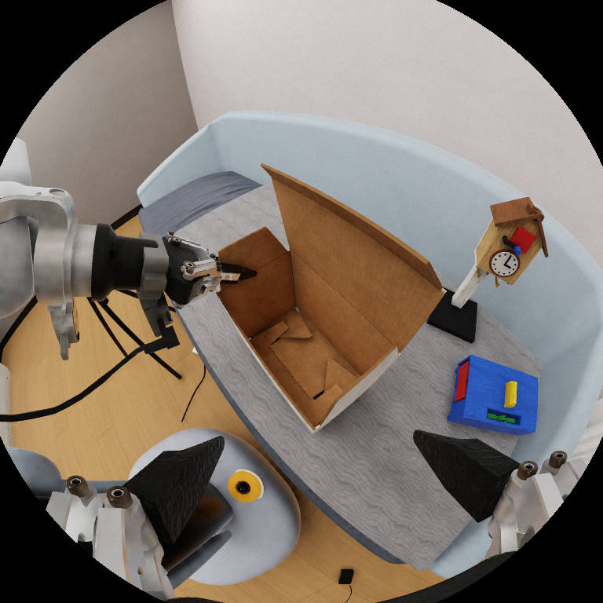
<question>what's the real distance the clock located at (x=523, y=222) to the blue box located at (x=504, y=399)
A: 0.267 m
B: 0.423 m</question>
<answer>A</answer>
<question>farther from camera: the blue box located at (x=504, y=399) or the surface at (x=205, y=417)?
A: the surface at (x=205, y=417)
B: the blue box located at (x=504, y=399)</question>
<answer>A</answer>
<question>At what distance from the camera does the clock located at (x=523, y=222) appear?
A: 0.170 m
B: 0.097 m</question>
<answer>A</answer>
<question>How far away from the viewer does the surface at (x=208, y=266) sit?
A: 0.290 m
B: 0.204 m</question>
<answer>B</answer>
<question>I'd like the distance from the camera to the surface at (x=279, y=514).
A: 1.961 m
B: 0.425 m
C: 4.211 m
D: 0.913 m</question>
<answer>B</answer>
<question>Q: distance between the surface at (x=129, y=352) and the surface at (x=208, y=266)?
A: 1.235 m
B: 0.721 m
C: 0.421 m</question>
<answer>A</answer>
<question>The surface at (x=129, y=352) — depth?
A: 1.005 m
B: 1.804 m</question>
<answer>A</answer>
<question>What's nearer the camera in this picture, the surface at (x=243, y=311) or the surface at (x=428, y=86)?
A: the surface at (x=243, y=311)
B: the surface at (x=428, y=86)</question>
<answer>A</answer>
